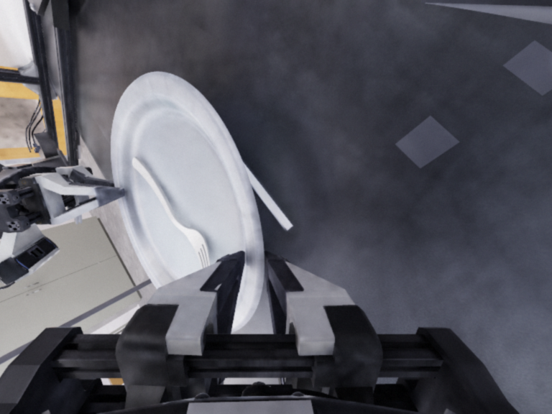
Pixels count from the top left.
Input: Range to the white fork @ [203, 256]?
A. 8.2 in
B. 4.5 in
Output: A.
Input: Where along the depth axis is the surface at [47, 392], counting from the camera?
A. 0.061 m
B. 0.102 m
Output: A.
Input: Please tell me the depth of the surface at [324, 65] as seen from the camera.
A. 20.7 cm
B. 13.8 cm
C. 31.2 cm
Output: B.
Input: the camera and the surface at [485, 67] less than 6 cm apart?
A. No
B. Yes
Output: A.
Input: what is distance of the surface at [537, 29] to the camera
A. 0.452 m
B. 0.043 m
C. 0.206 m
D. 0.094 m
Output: D.
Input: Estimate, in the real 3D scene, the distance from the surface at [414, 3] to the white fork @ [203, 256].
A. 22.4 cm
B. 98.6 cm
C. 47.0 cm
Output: A.
